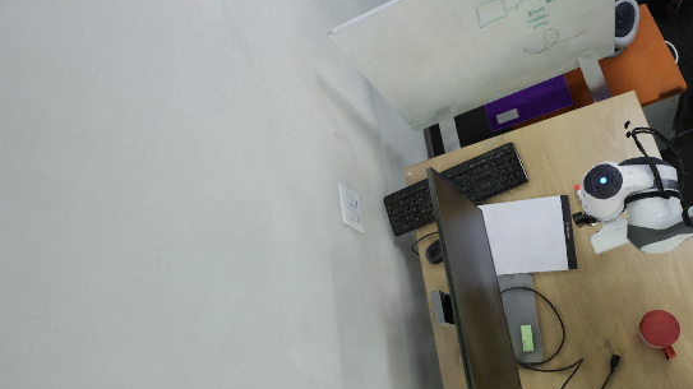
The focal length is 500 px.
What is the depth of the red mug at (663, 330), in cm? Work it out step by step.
Actual size ≈ 8.7 cm
Endpoints: (652, 346), (674, 316)
Apparent size = √((674 - 652)² + (346 - 316)²) = 37 px
Depth = focal length × actual size / apparent size = 500 × 8.7 / 37 = 117.6 cm
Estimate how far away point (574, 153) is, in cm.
146.6
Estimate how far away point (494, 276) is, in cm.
125.4
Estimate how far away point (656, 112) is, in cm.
175.3
